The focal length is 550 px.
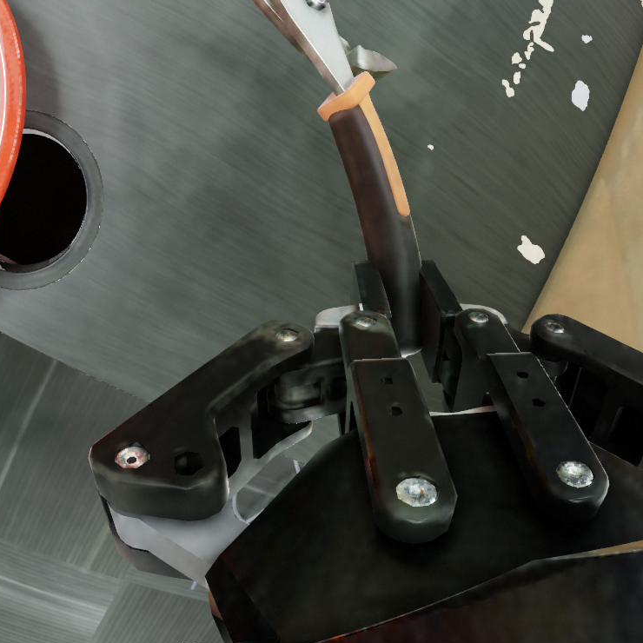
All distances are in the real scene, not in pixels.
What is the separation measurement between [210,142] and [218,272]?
0.219 ft

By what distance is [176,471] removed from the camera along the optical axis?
0.287 ft

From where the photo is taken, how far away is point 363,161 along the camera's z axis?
0.16 metres

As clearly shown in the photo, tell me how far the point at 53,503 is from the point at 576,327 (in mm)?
1132

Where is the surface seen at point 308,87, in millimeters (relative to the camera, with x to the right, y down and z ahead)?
(-6, -124, 273)

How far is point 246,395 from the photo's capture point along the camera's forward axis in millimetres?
107

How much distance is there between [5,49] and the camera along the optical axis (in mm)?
170

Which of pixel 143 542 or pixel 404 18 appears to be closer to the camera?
pixel 143 542

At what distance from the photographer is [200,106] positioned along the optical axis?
0.833 feet

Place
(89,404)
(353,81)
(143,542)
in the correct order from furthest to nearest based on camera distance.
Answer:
1. (89,404)
2. (353,81)
3. (143,542)

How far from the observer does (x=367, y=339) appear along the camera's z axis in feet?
0.39

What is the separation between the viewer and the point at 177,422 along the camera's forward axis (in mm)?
94

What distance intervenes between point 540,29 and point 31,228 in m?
0.37

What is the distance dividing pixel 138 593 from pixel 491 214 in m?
1.19

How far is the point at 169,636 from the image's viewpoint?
1.19m

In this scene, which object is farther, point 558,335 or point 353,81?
point 353,81

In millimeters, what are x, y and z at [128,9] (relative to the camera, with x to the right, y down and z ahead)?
(-95, -151, 226)
